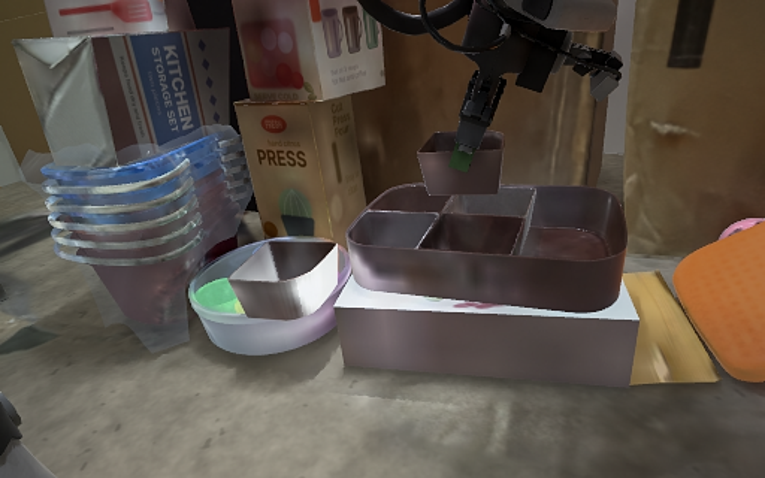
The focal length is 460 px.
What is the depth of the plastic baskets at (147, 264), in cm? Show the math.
Actual size ≈ 26.7 cm
Endpoints: (131, 145), (159, 350)
Size in pixels = √((159 − 131)² + (350 − 145)²) = 207 px
Distance from the camera = focal length × actual size / size in pixels = 460 × 26.7 / 207 = 59.3 cm
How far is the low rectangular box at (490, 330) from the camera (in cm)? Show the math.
Actual size ≈ 40.9 cm
Endpoints: (339, 334), (691, 327)
Size in pixels = √((691 − 339)² + (334 − 327)²) = 352 px
Distance from the camera = focal length × actual size / size in pixels = 460 × 40.9 / 352 = 53.4 cm
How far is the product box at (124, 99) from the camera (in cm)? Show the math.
Actual size ≈ 12.6 cm
Endpoints: (120, 34), (127, 146)
Size in pixels = √((127 − 120)² + (146 − 34)²) = 112 px
Distance from the camera = focal length × actual size / size in pixels = 460 × 12.6 / 112 = 51.8 cm
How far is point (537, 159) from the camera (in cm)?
72.0
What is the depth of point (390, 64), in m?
0.750
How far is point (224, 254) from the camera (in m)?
0.714
